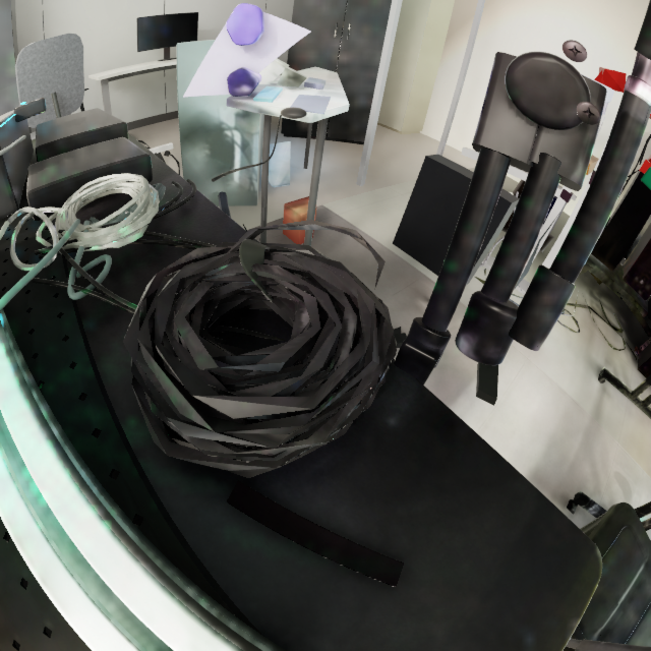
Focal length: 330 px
**Question:** Work out how far the light purple blob at (250, 27) is from the camera's viewpoint. Use a full sentence.
**Answer:** The camera is separated from the light purple blob at (250, 27) by 60 centimetres.

**Question:** the camera and the black strip at (298, 526) more than 27 centimetres apart?
**Answer:** no

**Question:** What's the distance from my viewpoint to point (208, 501)? Use a full sentence.
**Answer:** Seen from the camera, point (208, 501) lies at a depth of 13 centimetres.

**Question:** Straight-line distance, the black strip at (298, 526) to point (469, 226)? Use a full sentence.
**Answer:** The straight-line distance between the black strip at (298, 526) and point (469, 226) is 16 centimetres.

**Question:** For this image, is the camera closer to point (124, 307) or not, when compared with point (585, 236)?
**Answer:** no

**Question:** i need the depth for point (469, 226)
Use a full sentence.
**Answer:** Along the camera's viewing axis, point (469, 226) is 15 centimetres out.

**Question:** Which sits in front relative to the camera, point (89, 391) or point (553, 104)? Use a full sentence.
**Answer:** For point (89, 391) versus point (553, 104), closer to the camera is point (553, 104).

